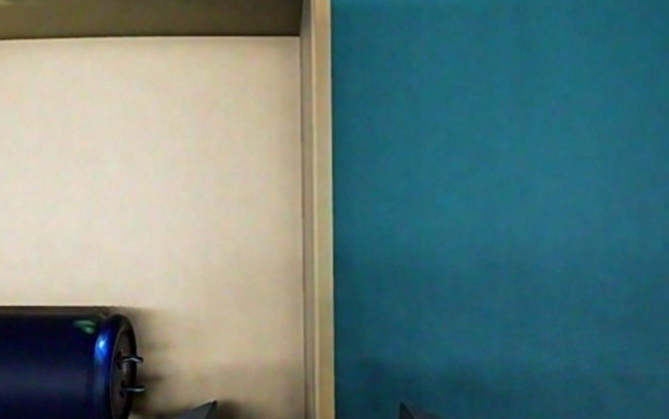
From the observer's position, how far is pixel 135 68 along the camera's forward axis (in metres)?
0.19

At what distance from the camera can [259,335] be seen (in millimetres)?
192

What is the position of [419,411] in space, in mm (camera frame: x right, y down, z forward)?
(20, 47, 140)

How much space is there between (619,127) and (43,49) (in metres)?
0.19

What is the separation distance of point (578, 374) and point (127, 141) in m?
0.17

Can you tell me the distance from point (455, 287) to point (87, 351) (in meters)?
0.12

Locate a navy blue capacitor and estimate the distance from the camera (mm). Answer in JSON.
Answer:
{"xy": [65, 352], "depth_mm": 155}

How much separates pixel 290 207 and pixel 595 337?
111 mm

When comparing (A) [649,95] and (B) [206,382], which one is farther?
(A) [649,95]

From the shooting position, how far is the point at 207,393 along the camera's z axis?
7.48 inches

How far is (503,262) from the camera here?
0.676ft

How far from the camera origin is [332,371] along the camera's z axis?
4.46 inches

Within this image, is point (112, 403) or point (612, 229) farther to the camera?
point (612, 229)

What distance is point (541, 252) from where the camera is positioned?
20.7cm

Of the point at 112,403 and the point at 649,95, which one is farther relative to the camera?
the point at 649,95

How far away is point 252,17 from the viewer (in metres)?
0.17

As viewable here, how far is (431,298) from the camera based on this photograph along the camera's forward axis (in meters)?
0.20

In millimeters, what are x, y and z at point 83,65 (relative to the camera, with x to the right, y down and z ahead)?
(-80, -46, 188)
